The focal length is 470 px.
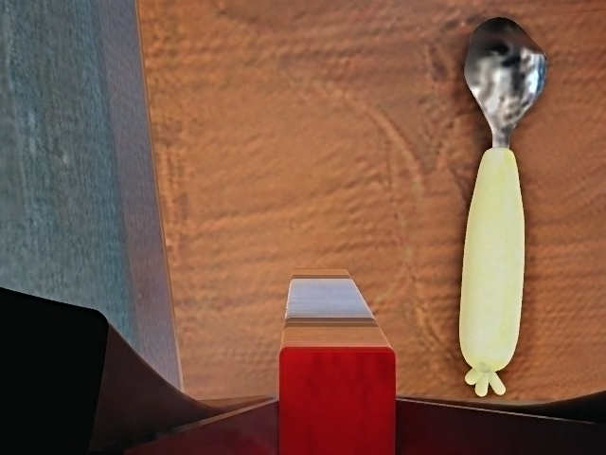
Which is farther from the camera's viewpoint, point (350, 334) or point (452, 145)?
point (452, 145)

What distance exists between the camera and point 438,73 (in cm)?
18.9

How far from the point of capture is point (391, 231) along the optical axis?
0.194 meters

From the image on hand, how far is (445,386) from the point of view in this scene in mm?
198

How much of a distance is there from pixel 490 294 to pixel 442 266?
0.078ft

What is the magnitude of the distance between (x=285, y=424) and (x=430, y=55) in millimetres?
164

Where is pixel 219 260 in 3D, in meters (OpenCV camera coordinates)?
(-0.035, 0.014, 0.196)

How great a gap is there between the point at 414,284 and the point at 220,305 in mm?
81

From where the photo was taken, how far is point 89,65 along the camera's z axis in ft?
0.958

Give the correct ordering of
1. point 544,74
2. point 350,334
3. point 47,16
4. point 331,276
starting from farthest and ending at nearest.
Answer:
point 47,16 > point 544,74 > point 331,276 > point 350,334

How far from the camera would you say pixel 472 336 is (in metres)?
0.179

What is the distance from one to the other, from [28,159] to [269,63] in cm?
12.9

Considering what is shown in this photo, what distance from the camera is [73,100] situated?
0.888 feet

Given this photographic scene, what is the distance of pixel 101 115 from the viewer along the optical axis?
0.302 metres

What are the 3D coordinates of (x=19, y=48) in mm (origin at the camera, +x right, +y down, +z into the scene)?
(-137, -86, 229)

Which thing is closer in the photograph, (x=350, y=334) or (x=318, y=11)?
(x=350, y=334)

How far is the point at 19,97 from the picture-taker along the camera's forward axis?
0.226 metres
